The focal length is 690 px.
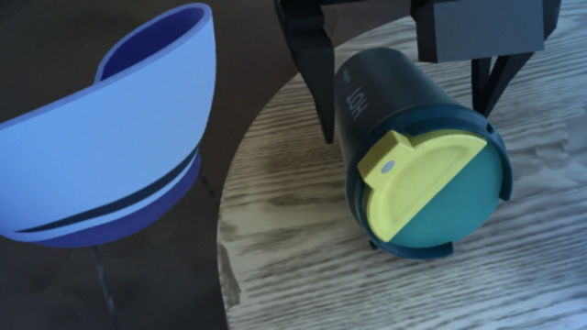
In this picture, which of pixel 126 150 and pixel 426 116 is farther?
pixel 126 150

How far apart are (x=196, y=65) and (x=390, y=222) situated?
92.6 centimetres

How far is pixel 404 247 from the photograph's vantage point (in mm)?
372

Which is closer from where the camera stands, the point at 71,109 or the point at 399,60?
the point at 399,60

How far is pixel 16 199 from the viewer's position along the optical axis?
1228 millimetres

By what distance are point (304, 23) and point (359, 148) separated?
6.8cm

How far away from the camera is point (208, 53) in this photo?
4.177ft

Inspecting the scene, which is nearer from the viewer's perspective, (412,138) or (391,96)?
(412,138)

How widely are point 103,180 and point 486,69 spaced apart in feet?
3.107

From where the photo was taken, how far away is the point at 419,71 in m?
0.407

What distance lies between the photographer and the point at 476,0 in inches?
10.02

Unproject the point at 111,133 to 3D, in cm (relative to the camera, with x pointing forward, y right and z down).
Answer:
(115.8, -30.7, -5.3)

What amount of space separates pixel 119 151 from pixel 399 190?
919mm

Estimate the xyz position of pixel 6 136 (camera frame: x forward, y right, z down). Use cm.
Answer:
(113.7, -47.5, -4.8)

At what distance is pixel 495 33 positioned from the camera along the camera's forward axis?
25.8 cm

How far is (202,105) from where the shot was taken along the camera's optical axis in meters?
1.313

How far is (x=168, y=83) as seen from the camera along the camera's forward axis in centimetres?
117.5
